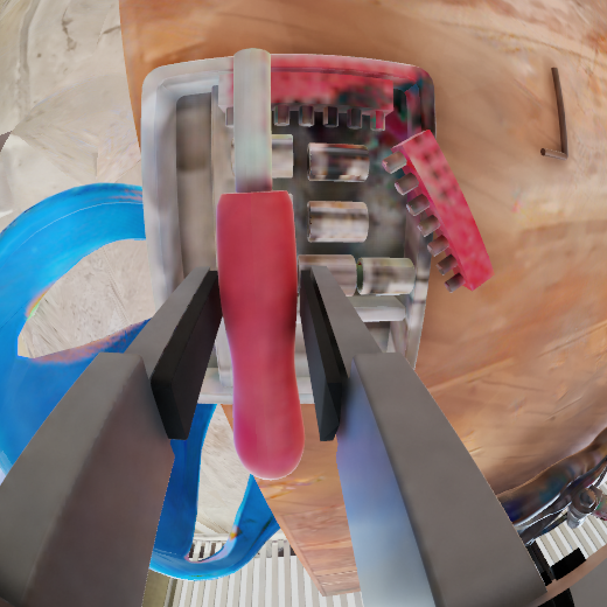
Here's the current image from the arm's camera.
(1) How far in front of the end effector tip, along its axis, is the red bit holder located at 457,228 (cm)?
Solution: 2.5 centimetres
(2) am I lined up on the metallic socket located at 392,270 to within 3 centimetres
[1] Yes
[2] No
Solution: [2]
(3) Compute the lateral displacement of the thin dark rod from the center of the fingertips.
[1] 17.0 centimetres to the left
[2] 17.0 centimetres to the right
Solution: [2]
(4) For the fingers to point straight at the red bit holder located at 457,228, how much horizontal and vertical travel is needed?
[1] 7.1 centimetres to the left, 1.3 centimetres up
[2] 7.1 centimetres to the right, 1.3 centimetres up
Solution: [2]
